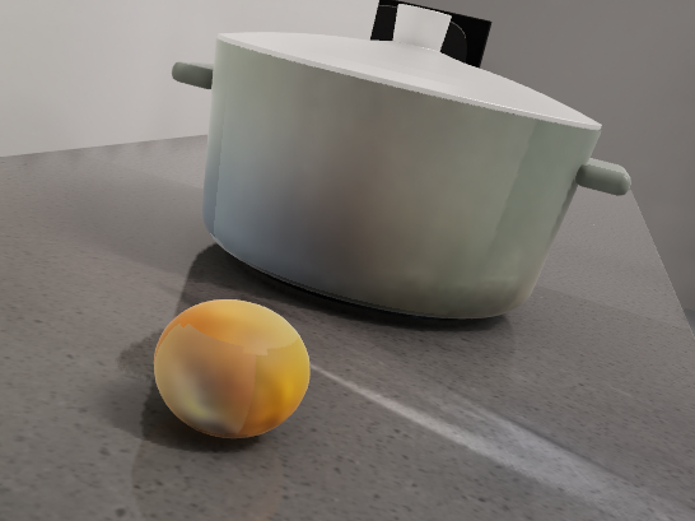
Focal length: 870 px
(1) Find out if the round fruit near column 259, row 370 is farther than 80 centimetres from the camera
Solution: no
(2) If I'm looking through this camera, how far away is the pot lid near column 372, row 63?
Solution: approx. 48 centimetres
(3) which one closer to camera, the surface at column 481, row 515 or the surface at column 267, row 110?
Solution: the surface at column 481, row 515
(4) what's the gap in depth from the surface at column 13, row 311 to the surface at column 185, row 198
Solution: approx. 32 centimetres
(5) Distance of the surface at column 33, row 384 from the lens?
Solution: approx. 34 centimetres
